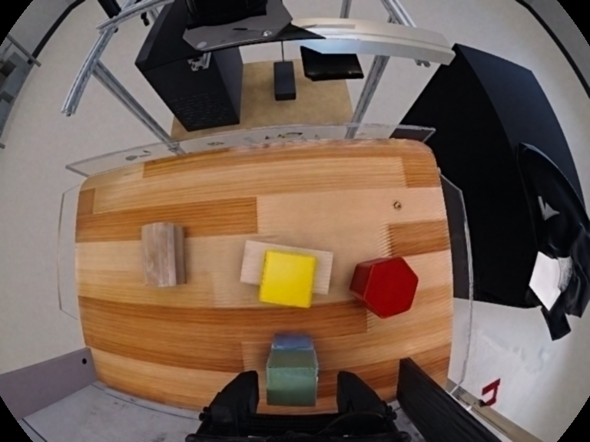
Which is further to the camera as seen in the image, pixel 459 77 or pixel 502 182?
pixel 459 77

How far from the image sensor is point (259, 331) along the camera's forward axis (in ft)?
0.58

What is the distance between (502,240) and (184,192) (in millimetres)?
444

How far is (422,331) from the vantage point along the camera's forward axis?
0.571 ft

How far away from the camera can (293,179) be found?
0.20 meters

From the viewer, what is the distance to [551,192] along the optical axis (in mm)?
189

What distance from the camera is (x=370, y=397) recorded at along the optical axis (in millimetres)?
95

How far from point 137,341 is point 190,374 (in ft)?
0.21

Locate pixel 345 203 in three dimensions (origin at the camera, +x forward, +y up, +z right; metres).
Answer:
(0.193, 0.014, 0.042)

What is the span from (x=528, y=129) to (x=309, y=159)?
0.40m

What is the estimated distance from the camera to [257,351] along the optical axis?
0.568ft

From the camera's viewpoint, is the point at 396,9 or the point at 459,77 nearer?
the point at 396,9

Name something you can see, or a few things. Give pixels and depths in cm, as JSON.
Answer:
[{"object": "red hexagonal prism", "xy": [379, 281], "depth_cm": 14.2}, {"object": "black cloth", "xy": [561, 237], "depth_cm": 18.9}, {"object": "green cube", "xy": [299, 382], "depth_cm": 11.5}, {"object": "blue cube", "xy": [303, 343], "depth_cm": 15.4}, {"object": "yellow cube", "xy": [283, 277], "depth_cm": 12.6}, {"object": "wooden block", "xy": [170, 245], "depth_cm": 16.1}]

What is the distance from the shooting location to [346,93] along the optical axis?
0.62m

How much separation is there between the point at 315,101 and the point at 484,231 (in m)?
0.54

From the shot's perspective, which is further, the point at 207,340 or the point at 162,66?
the point at 162,66

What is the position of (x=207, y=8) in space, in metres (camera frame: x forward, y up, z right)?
(0.152, 0.206, -0.085)

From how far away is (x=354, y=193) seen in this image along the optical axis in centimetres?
19.4
